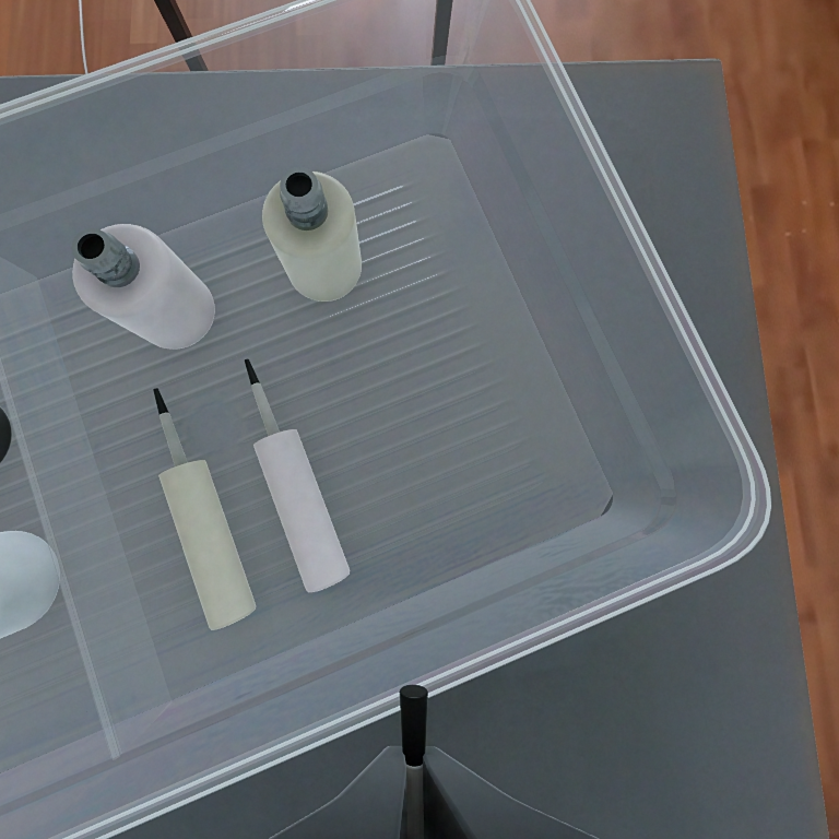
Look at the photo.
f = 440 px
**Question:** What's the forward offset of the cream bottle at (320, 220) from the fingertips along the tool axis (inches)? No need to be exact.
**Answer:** The cream bottle at (320, 220): 2 in.

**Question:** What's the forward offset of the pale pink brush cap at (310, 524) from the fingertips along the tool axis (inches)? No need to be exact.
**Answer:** The pale pink brush cap at (310, 524): 3 in.

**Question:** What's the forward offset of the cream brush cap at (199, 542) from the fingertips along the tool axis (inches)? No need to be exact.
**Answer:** The cream brush cap at (199, 542): 3 in.

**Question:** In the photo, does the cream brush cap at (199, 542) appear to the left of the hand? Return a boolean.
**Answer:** True

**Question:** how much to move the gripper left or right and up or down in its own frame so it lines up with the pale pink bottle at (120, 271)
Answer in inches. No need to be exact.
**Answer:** The gripper should go 3 in to the left and 4 in up.

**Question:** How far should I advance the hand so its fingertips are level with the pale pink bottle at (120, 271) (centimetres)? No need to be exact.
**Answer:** Around 4 cm to go.

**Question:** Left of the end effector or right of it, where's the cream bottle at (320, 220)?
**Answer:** Left, as far as I can tell.

